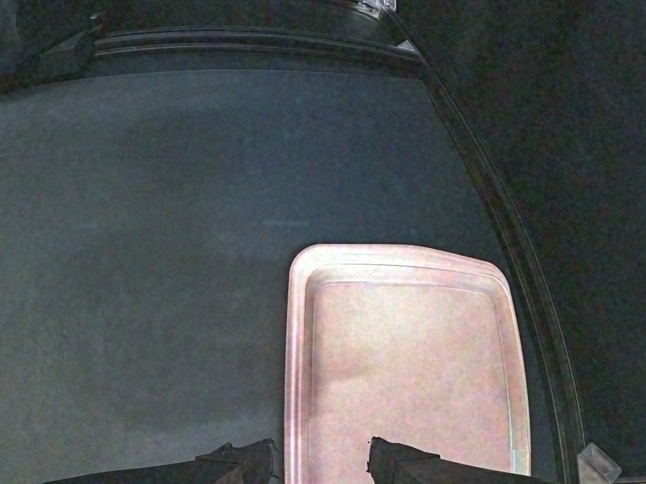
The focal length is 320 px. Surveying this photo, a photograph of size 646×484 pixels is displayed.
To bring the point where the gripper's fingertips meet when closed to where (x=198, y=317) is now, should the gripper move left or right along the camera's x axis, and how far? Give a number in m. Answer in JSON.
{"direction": "left", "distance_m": 0.062}

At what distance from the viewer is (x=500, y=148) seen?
0.268 m

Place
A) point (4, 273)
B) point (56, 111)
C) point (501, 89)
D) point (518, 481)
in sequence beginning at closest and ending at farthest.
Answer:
point (518, 481) < point (4, 273) < point (56, 111) < point (501, 89)

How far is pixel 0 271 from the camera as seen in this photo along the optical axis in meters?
0.124

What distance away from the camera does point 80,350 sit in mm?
125

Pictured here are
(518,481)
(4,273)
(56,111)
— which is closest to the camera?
(518,481)

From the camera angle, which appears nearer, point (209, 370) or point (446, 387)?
point (209, 370)

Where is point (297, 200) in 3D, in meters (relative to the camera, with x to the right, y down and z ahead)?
(-0.016, -0.025, 0.197)

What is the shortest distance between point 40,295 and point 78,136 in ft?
0.383

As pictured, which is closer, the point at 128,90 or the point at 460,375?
the point at 460,375

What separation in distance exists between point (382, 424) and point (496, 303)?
0.372 ft

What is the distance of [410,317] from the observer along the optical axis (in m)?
0.178

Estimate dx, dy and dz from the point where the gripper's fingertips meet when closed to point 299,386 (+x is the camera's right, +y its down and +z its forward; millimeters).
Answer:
(-11, -4, 42)

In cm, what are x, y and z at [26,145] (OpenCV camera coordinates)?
(-21.9, -7.2, 16.2)

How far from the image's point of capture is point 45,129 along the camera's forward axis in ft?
0.562

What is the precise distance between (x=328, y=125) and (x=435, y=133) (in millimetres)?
103

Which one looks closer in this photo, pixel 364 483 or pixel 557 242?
pixel 364 483

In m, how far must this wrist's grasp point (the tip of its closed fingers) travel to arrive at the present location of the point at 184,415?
0.074

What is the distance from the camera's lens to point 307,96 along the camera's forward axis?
0.245 meters

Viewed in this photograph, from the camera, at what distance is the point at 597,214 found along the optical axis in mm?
168

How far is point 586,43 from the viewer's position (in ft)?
0.473

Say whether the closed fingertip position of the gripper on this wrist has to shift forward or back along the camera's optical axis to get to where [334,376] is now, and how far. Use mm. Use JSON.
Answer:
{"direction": "forward", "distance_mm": 59}

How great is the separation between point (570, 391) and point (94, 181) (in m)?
0.346

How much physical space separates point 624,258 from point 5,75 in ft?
1.545

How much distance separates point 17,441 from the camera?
0.294ft

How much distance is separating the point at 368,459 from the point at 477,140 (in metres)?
0.262

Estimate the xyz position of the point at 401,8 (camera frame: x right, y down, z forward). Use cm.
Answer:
(10.9, -32.6, 36.1)
